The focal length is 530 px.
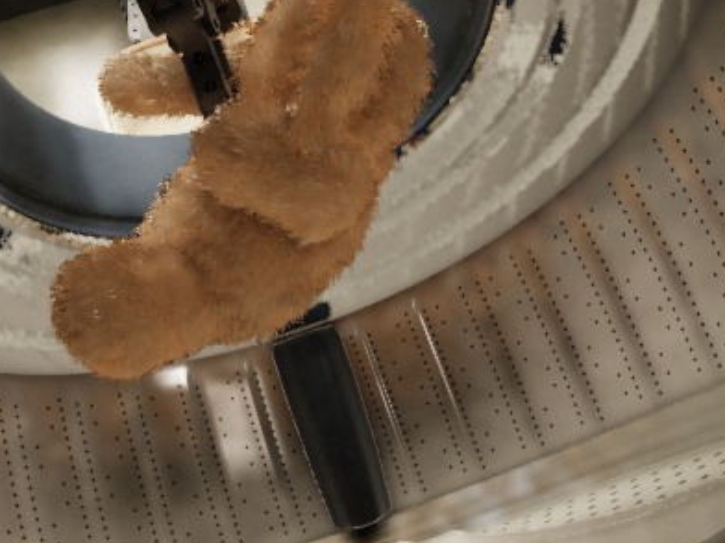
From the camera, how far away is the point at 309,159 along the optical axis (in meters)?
0.184

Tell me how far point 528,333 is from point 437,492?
15.4 centimetres

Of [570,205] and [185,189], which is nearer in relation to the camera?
[185,189]

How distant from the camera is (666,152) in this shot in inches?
12.40

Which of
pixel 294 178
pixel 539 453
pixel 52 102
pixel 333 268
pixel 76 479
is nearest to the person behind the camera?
pixel 294 178

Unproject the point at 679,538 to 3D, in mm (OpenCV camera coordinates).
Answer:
(115, 92, 149)

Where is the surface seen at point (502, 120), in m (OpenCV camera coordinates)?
(0.100, -0.100, 0.353)

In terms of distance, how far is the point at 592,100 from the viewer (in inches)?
12.82

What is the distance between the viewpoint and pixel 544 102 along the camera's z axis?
0.330 metres

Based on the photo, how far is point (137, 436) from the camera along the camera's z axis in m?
0.389

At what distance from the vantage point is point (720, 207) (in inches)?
11.38

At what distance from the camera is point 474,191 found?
1.338ft

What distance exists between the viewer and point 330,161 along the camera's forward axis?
0.188 meters

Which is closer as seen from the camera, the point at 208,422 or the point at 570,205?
the point at 570,205

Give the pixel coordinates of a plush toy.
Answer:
[315, 87]

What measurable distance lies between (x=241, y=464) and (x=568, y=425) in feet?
0.893

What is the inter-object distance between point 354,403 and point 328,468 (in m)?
0.060

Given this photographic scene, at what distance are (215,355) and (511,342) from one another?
0.845 feet
